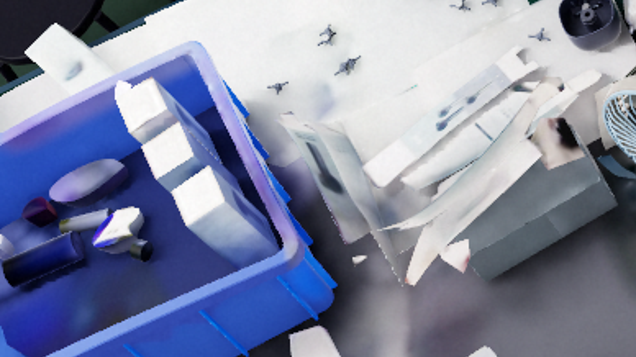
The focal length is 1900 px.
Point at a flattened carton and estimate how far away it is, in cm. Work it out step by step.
Position in the image: (479, 195)
Edges: (411, 259), (563, 118)
Apparent size = √((563 − 411)² + (259 − 118)²) = 207 px
Physical size ≈ 29.7 cm
Distance from the camera = focal length × physical size ÷ apparent size = 1900 × 29.7 ÷ 207 = 272.6 cm
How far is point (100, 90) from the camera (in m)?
2.975
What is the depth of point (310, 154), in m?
2.896
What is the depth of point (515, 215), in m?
2.745
